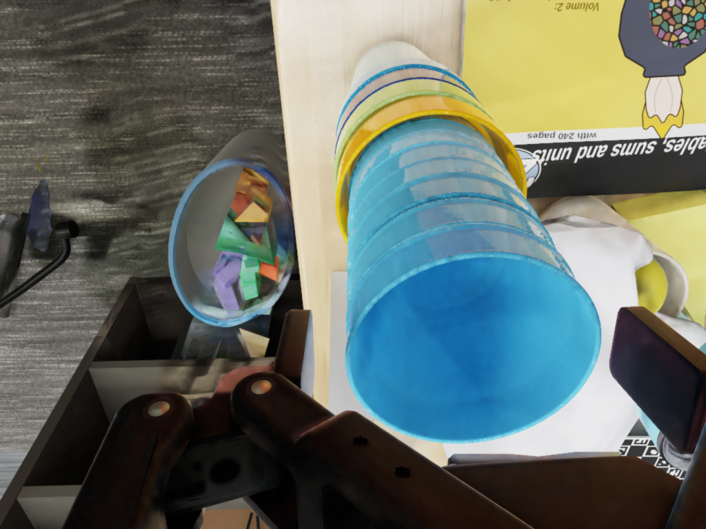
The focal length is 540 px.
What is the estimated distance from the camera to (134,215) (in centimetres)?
164.4

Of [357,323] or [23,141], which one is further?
[23,141]

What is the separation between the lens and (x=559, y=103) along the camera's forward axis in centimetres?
44.6

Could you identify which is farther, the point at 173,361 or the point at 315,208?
the point at 173,361

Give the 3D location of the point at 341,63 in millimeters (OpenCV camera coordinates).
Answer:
(-9, -163, 438)

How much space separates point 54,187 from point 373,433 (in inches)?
69.28

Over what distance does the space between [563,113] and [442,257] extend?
1.210 ft

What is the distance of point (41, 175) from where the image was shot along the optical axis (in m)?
1.57

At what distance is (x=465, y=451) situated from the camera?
1.776 feet

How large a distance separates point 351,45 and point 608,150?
0.24 m

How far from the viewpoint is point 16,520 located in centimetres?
110.0

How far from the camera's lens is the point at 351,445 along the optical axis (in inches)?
3.28

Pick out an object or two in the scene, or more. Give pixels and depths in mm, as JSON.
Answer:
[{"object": "light blue cup", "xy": [493, 326], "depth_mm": 208}]

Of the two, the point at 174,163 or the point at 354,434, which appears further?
the point at 174,163

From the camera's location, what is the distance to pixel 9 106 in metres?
1.46

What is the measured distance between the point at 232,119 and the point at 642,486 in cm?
151.7

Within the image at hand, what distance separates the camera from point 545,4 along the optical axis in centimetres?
40.4

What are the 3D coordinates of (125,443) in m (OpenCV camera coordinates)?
(-0.038, 0.030, 0.091)
